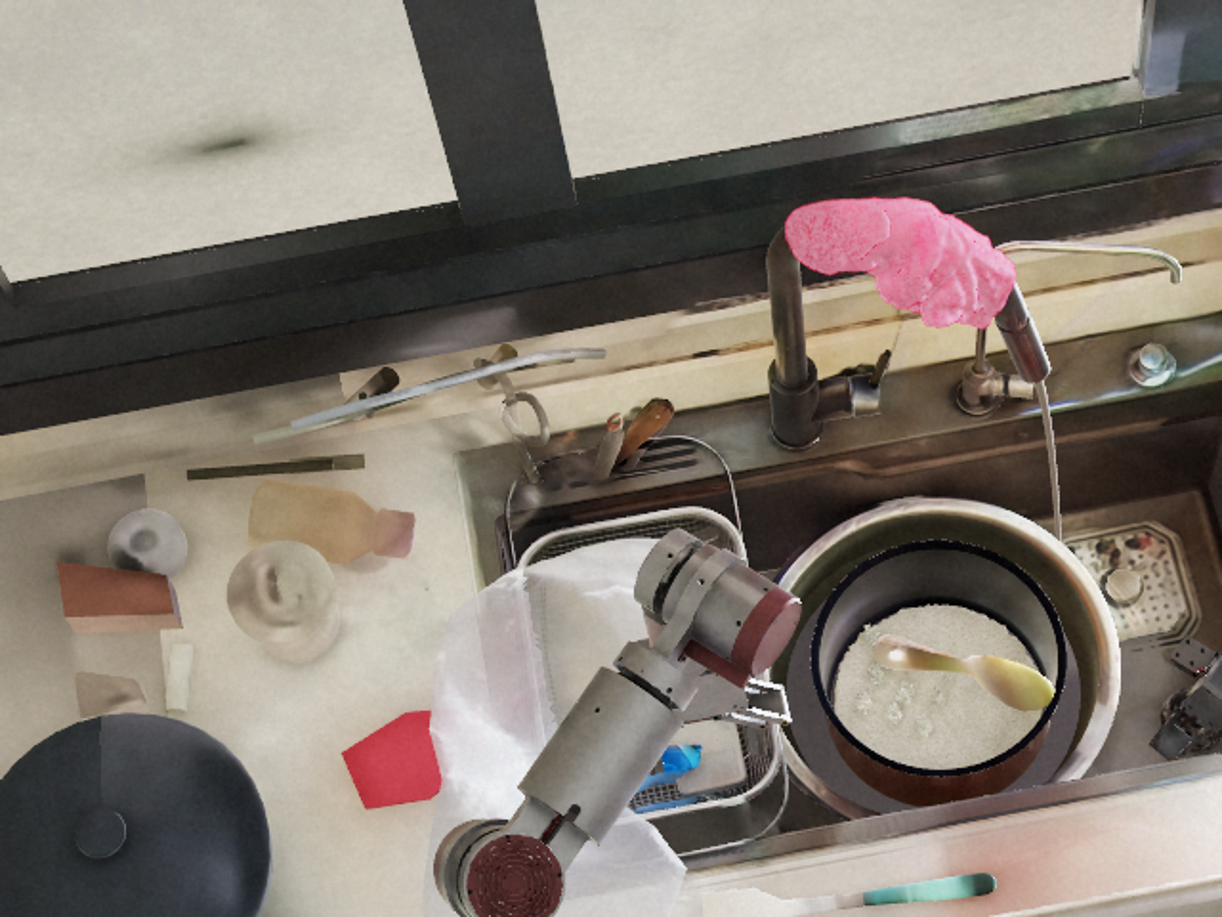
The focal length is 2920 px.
Query: Hey, how wide's the off-white container located at (294, 602) in feet? Just the number.
Result: 0.4
Query: Is the pink towel's width bigger than 0.4 feet? Return a boolean.
Result: false
Query: Distance of the mint green handled utensil located at (747, 906) relative to the dark tap spout located at (789, 350) in feet? Just the number.
Result: 1.6
Query: How long do you think the pink towel is in feet? Just the number.
Result: 0.6
